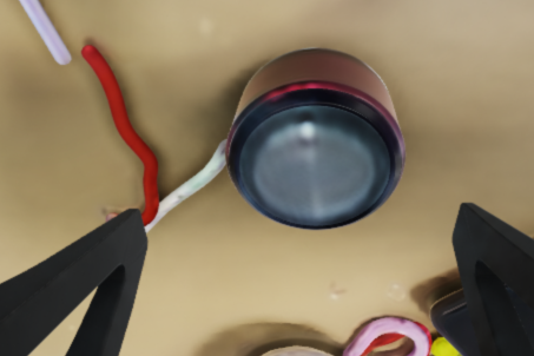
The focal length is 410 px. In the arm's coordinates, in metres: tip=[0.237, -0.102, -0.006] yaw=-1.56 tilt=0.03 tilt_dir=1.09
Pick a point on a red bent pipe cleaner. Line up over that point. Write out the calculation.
Red bent pipe cleaner: at (147, 157)
Where the gripper would land: (301, 145)
Gap right in the picture ≈ -0.074 m
Gap up in the picture ≈ -0.030 m
Picture right, in the arm's axes = (cos(yaw), sin(yaw)) = (cos(-1.56), sin(-1.56)) = (0.011, -1.000)
Picture up, in the arm's axes = (-sin(yaw), cos(yaw)) = (1.000, 0.011)
Move = gap right * picture right + gap up * picture up = -0.074 * (0.011, -1.000) + (-0.030) * (1.000, 0.011) = (-0.031, 0.074) m
New position = tip + move = (0.237, -0.102) + (-0.031, 0.074) = (0.206, -0.028) m
Distance to move = sqrt((-0.031)^2 + 0.074^2) = 0.080 m
Lined up before the move (within 0.02 m)? 0.080 >= 0.02, so no
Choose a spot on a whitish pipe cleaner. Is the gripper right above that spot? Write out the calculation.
Whitish pipe cleaner: at (210, 172)
Where the gripper would land: (301, 145)
Gap right in the picture ≈ -0.043 m
Gap up in the picture ≈ -0.035 m
Picture right, in the arm's axes = (cos(yaw), sin(yaw)) = (cos(-1.56), sin(-1.56)) = (0.011, -1.000)
Picture up, in the arm's axes = (-sin(yaw), cos(yaw)) = (1.000, 0.011)
Move = gap right * picture right + gap up * picture up = -0.043 * (0.011, -1.000) + (-0.035) * (1.000, 0.011) = (-0.035, 0.043) m
New position = tip + move = (0.237, -0.102) + (-0.035, 0.043) = (0.202, -0.059) m
Distance to move = sqrt((-0.035)^2 + 0.043^2) = 0.055 m
Lined up (within 0.02 m)? 0.055 >= 0.02, so no
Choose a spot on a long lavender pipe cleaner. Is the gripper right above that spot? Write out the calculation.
Long lavender pipe cleaner: at (50, 34)
Where the gripper would land: (301, 145)
Gap right in the picture ≈ -0.105 m
Gap up in the picture ≈ 0.029 m
Picture right, in the arm's axes = (cos(yaw), sin(yaw)) = (cos(-1.56), sin(-1.56)) = (0.011, -1.000)
Picture up, in the arm's axes = (-sin(yaw), cos(yaw)) = (1.000, 0.011)
Move = gap right * picture right + gap up * picture up = -0.105 * (0.011, -1.000) + 0.029 * (1.000, 0.011) = (0.028, 0.105) m
New position = tip + move = (0.237, -0.102) + (0.028, 0.105) = (0.265, 0.003) m
Distance to move = sqrt(0.028^2 + 0.105^2) = 0.109 m
Lined up (within 0.02 m)? 0.109 >= 0.02, so no
